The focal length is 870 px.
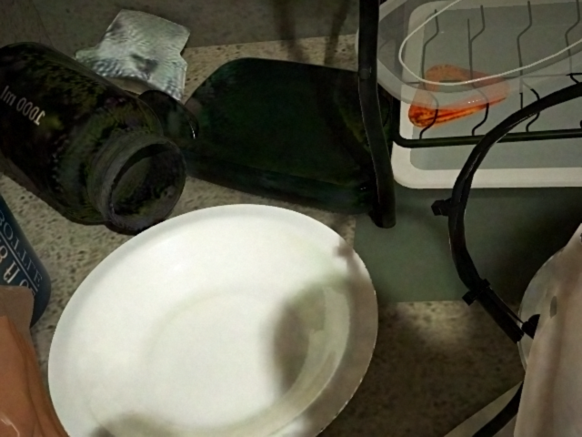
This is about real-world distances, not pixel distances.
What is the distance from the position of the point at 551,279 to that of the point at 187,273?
486mm

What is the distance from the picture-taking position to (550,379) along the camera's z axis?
183mm

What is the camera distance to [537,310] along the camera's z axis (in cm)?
54.3

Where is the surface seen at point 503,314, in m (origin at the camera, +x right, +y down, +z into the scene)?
(0.094, 0.043, 0.387)

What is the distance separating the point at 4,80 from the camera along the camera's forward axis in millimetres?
703

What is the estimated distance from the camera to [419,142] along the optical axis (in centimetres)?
61.8

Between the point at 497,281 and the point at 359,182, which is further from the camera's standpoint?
the point at 359,182

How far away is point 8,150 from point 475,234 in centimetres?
37.4

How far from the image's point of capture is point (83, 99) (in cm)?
67.3

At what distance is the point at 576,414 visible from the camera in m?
0.17

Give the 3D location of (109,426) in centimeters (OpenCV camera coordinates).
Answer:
(-11.7, 13.4, 56.0)

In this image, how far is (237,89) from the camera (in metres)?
0.79

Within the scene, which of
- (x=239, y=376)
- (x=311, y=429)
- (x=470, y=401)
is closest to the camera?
(x=311, y=429)

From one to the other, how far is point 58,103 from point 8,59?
8.0cm

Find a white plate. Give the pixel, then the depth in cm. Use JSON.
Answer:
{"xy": [235, 354], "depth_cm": 61.4}

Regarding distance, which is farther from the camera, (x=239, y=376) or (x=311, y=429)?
(x=239, y=376)

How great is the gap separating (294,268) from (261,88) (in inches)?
8.36

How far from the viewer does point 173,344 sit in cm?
63.1
